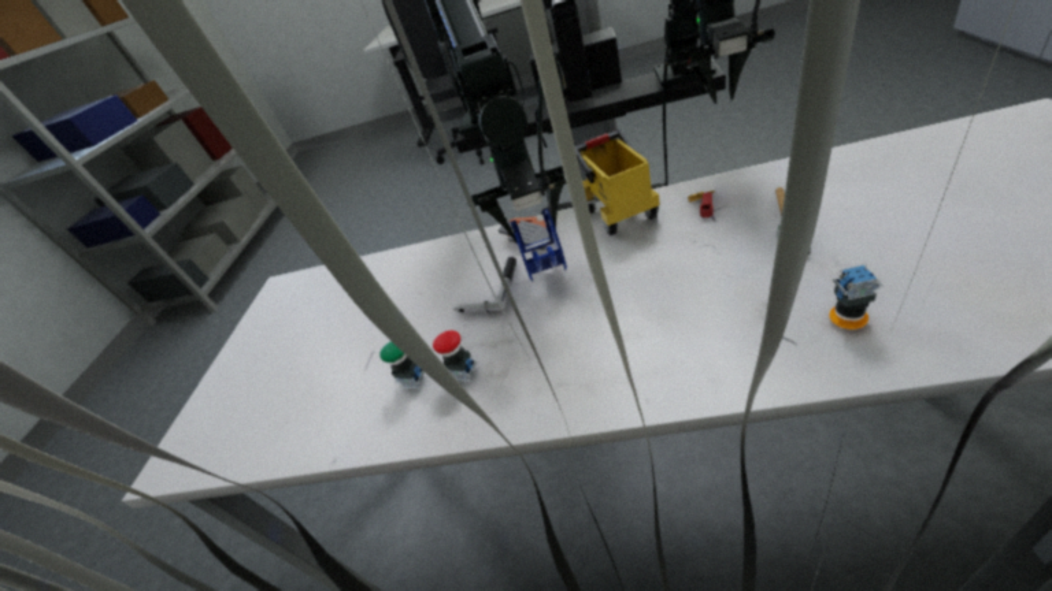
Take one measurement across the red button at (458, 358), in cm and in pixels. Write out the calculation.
Actual span: about 7.6 cm
Endpoints: (441, 333), (470, 376)
Span in the image = sqrt((470 - 441)^2 + (376 - 333)^2) = 52 px
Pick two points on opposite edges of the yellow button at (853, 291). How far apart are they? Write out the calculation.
Actual span: about 8.4 cm
Endpoints: (839, 326), (865, 264)
Span in the image = sqrt((865 - 839)^2 + (326 - 264)^2) = 67 px
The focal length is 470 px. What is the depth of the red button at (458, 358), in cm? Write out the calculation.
Distance from the camera = focal length * actual span / span in the image = 470 * 7.6 / 52 = 68.7 cm
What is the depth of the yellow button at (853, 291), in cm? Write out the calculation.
Distance from the camera = focal length * actual span / span in the image = 470 * 8.4 / 67 = 58.9 cm
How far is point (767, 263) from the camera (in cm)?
70.0
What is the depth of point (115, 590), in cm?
87.0
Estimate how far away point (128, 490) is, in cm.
63.4
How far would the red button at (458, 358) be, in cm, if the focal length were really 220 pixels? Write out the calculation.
Distance from the camera = focal length * actual span / span in the image = 220 * 7.6 / 52 = 32.2 cm
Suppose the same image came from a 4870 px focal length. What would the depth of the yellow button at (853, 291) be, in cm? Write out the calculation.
Distance from the camera = focal length * actual span / span in the image = 4870 * 8.4 / 67 = 610.6 cm
